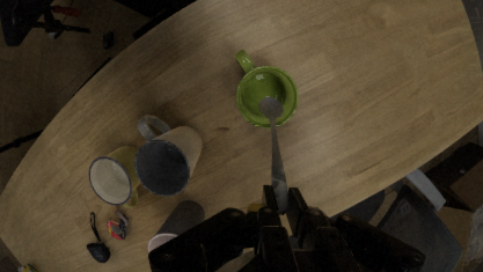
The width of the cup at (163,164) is 83 mm.
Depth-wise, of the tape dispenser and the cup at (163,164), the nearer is the cup.
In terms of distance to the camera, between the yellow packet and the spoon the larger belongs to the yellow packet.
